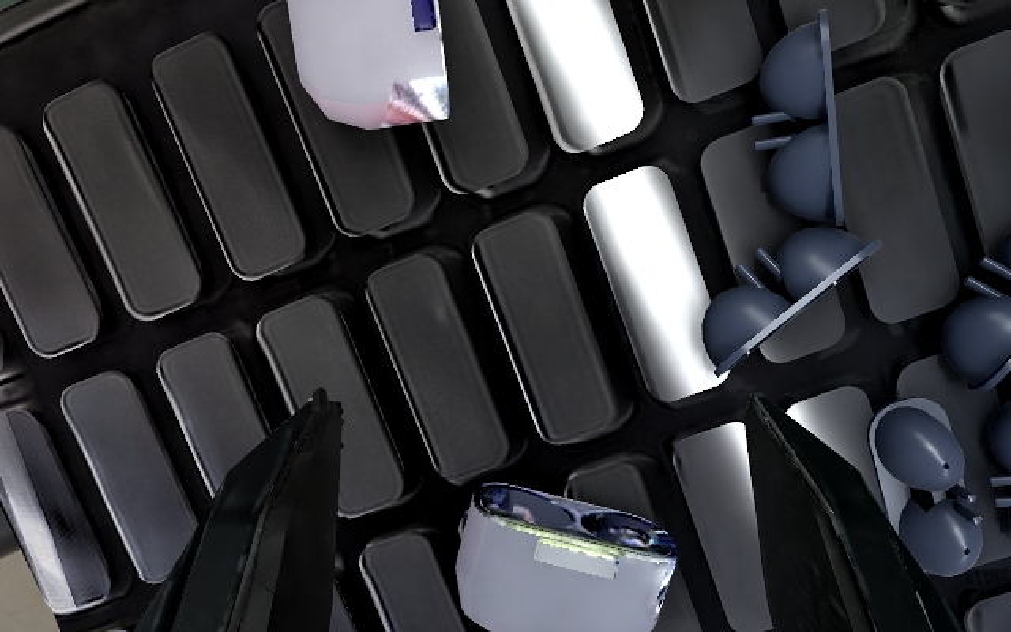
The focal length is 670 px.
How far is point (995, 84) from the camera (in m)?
0.17
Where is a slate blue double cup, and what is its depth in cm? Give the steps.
Location: (943, 534)
Edge pixels: (900, 400), (950, 575)
Size in pixels = sqrt((950 - 900)**2 + (575 - 400)**2) = 182 px
True size ~ 4.6 cm
Depth = focal length * true size / size in pixels = 670 * 4.6 / 182 = 16.9 cm
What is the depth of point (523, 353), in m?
0.18
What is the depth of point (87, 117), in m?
0.18
